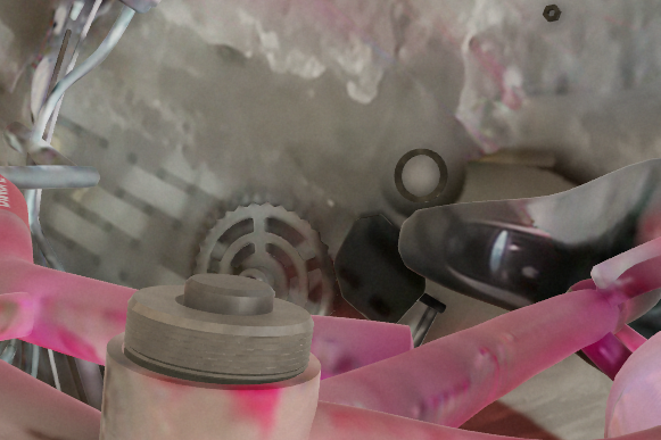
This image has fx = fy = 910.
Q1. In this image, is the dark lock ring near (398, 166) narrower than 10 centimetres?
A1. Yes

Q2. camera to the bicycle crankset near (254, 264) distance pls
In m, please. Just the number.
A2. 0.825

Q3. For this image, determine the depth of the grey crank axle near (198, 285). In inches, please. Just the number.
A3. 6.3

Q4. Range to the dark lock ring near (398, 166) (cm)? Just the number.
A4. 75.3

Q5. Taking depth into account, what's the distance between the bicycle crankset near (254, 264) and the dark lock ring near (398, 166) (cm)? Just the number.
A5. 15.8

